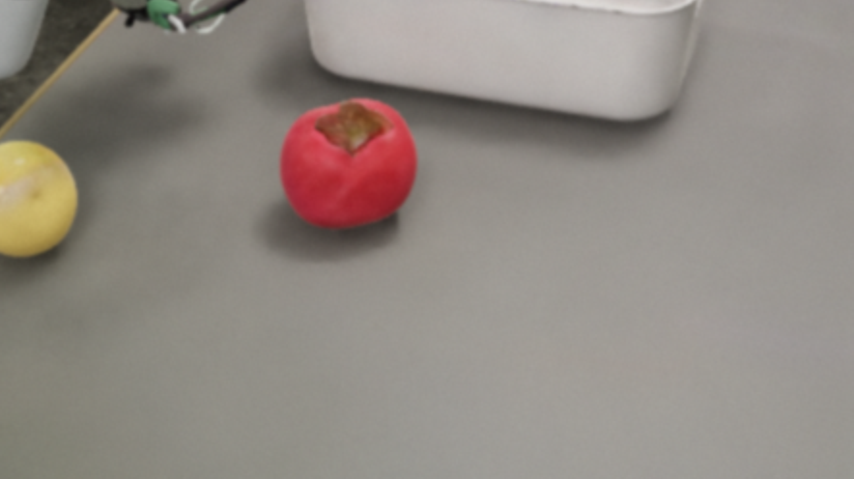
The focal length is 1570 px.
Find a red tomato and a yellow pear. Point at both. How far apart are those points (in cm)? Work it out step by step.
Red tomato: pixel (333, 169), depth ~ 93.0 cm
Yellow pear: pixel (26, 219), depth ~ 91.3 cm
Offset across the image ~ 18.1 cm
Depth offset = 93.0 - 91.3 = 1.7 cm
Total distance = sqrt(offset across the image**2 + depth offset**2) = sqrt(18.1**2 + 1.7**2) = 18.2 cm
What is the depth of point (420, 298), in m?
0.914
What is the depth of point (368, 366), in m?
0.867
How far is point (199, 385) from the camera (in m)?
0.857
